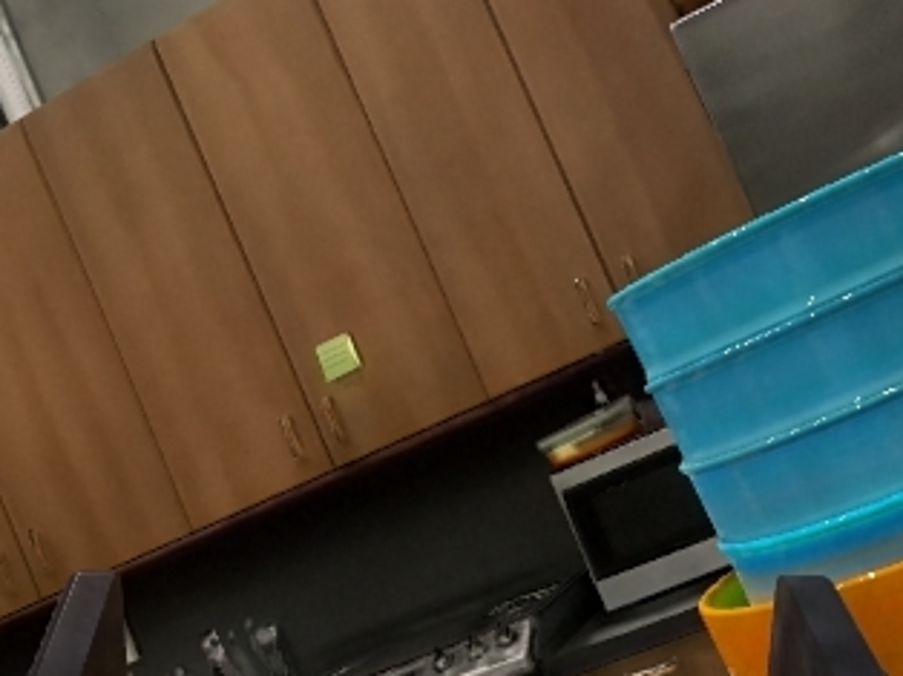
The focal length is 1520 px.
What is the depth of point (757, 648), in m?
0.25
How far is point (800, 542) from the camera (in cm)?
24.5
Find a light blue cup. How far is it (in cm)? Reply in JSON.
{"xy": [849, 248], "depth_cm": 23.5}
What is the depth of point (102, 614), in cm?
18.4
